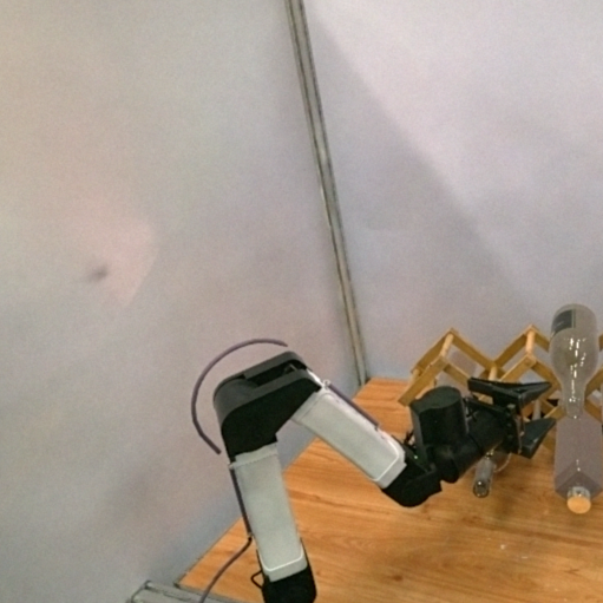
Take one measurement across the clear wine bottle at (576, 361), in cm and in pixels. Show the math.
Real size ~ 7.8 cm
Endpoints: (549, 361), (598, 361)
Apparent size = 598 - 549 = 49 px
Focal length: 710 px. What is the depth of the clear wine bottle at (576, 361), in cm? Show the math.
Depth = focal length * real size / apparent size = 710 * 7.8 / 49 = 113.0 cm
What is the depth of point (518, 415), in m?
1.01
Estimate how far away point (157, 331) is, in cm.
117.4
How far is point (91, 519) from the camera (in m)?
1.07
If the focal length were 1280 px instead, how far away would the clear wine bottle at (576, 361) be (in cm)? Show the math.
Depth = focal length * real size / apparent size = 1280 * 7.8 / 49 = 203.8 cm
